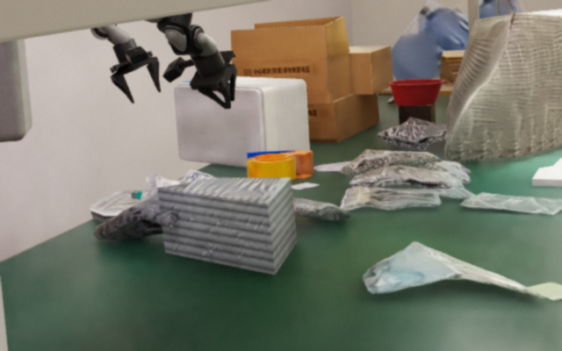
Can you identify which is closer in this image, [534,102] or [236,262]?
[236,262]

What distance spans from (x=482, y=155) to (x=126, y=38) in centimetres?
89.8

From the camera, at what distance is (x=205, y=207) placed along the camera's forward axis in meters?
1.83

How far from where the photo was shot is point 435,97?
3.09 metres

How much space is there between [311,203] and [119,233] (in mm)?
341

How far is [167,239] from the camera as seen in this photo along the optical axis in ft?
6.27

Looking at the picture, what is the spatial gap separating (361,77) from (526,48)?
0.65 meters

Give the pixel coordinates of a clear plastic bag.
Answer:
(511, 204)

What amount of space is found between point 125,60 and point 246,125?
370 millimetres

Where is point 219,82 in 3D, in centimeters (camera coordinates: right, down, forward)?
(-12.3, -18.4, 228.3)

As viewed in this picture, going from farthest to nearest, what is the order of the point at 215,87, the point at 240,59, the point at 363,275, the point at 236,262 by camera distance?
the point at 240,59 > the point at 215,87 > the point at 236,262 > the point at 363,275

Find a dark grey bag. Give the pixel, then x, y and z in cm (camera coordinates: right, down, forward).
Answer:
[143, 213], at (-22.9, 6.4, 191.0)

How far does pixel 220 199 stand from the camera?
1.80 meters

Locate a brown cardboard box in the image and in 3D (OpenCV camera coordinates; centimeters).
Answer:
(370,64), at (23.9, -29.8, 307.9)

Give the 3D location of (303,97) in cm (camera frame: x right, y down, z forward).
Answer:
(5.3, -18.4, 271.1)

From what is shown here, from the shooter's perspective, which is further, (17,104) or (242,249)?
(17,104)

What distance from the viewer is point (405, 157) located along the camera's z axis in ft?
7.91

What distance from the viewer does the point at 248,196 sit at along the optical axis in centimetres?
178.6

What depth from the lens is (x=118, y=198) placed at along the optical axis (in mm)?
2264

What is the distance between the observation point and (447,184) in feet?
7.53
